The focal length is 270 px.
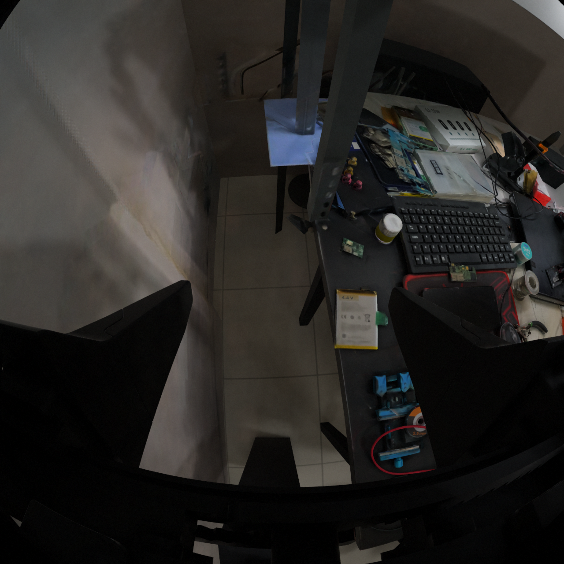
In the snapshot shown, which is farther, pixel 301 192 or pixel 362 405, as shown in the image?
pixel 301 192

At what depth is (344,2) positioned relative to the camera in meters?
0.534

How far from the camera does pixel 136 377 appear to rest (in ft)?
0.225

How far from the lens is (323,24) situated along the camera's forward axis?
28.6cm

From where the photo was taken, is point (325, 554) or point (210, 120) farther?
point (210, 120)

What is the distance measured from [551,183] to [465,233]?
1.928 feet

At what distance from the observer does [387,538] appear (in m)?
0.269

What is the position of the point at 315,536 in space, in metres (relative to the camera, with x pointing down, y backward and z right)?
(0.041, -0.030, 0.005)

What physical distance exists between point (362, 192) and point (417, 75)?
1.970 feet

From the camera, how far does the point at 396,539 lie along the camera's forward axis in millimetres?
267

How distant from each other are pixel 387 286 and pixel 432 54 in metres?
0.958

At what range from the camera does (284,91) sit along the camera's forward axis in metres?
0.584

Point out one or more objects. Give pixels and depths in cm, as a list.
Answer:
- thick dark cable [538,150]: 29.4 cm
- flat rectangular package [452,185]: 45.3 cm
- white phone battery [363,328]: 38.2 cm
- small green circuit board [461,274]: 39.4 cm
- black keyboard [424,238]: 41.4 cm

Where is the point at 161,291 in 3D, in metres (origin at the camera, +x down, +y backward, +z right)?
(0.003, -0.092, -0.043)

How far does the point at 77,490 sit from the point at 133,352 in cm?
4.2

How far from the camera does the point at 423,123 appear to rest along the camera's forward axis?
0.546 metres

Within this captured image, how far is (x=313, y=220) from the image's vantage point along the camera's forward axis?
0.446m
